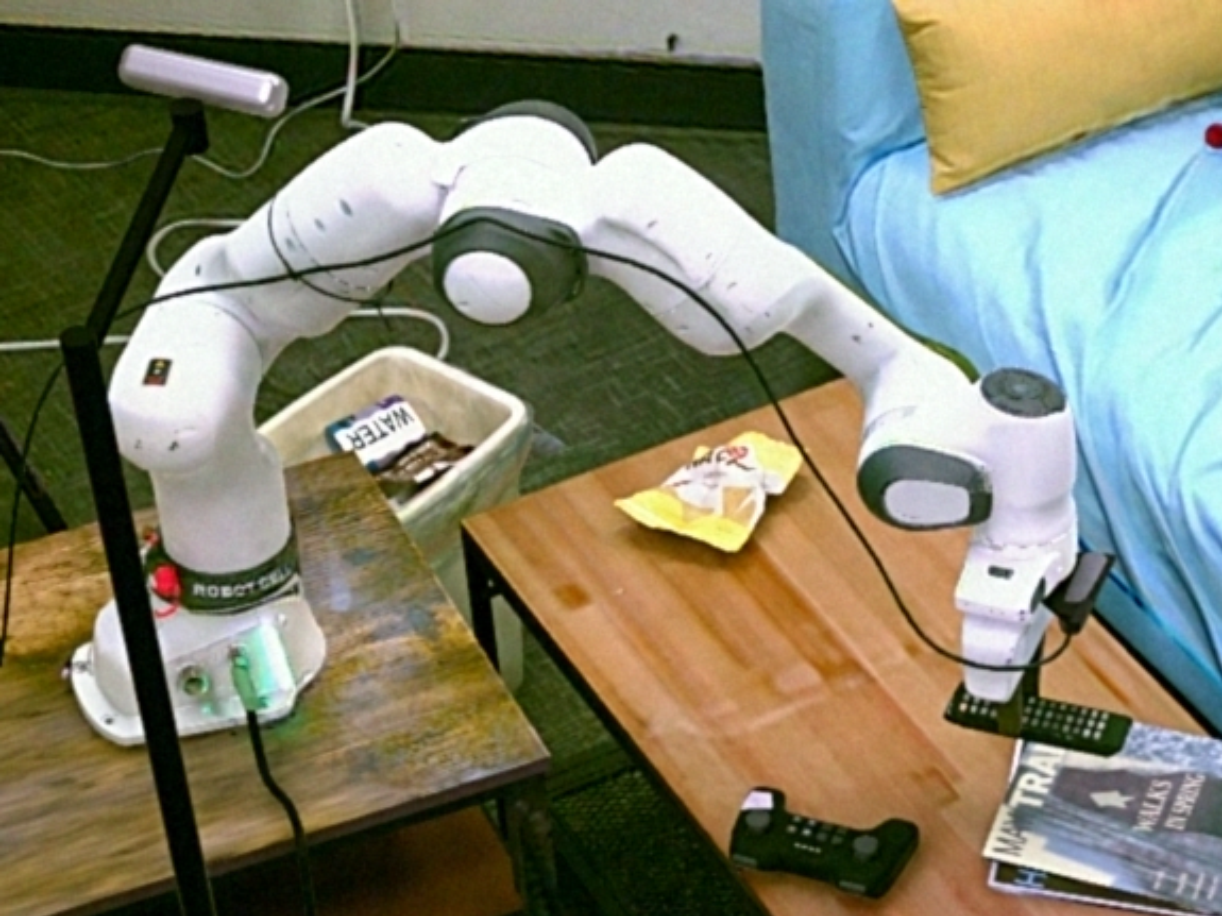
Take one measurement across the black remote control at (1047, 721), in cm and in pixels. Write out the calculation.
True size ≈ 16.0 cm
Edges: (950, 701), (1125, 738)
Size in the image = √((1125 − 950)² + (738 − 701)²) = 179 px
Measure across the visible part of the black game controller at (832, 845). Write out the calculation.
True size ≈ 15.5 cm
Edges: (735, 822), (907, 864)
Size in the image = √((907 − 735)² + (864 − 822)²) = 177 px
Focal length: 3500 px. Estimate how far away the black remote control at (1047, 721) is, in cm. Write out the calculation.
Depth = focal length × true size / size in the image = 3500 × 16.0 / 179 = 312.8 cm
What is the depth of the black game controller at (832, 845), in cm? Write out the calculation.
Depth = focal length × true size / size in the image = 3500 × 15.5 / 177 = 306.5 cm
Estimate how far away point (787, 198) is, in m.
4.100
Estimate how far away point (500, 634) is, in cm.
388.0
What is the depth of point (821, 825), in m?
3.062
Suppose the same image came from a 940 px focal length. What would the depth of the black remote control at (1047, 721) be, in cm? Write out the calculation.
Depth = focal length × true size / size in the image = 940 × 16.0 / 179 = 84.0 cm
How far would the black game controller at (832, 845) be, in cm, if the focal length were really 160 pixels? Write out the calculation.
Depth = focal length × true size / size in the image = 160 × 15.5 / 177 = 14.0 cm
